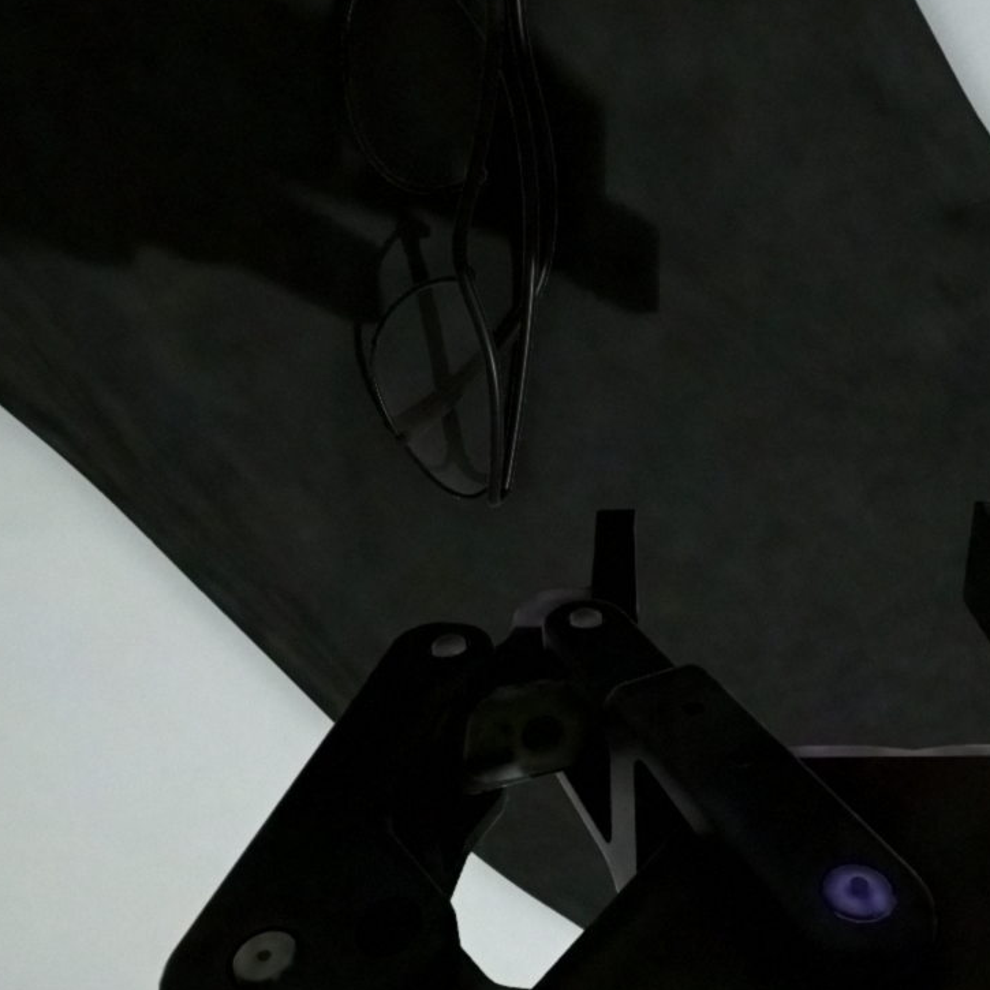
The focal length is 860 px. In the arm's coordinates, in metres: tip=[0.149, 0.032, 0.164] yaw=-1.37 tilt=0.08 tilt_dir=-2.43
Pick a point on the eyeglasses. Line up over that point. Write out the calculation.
Eyeglasses: at (402, 74)
Spot straight below the gripper: (737, 398)
Offset right in the picture ≈ -0.078 m
Offset up in the picture ≈ 0.082 m
Picture right, in the arm's axes = (cos(yaw), sin(yaw)) = (cos(-1.37), sin(-1.37)) = (0.199, -0.980)
Picture up, in the arm's axes = (-sin(yaw), cos(yaw)) = (0.980, 0.199)
Move = offset right × picture right + offset up × picture up = -0.078 × (0.199, -0.980) + 0.082 × (0.980, 0.199) = (0.065, 0.093) m
Goal = tip + move = (0.149, 0.032) + (0.065, 0.093) = (0.214, 0.125) m
Length of the move = √(0.065² + 0.093²) = 0.113 m
Already lined up (within 0.02 m)? 0.113 ≥ 0.02, so no
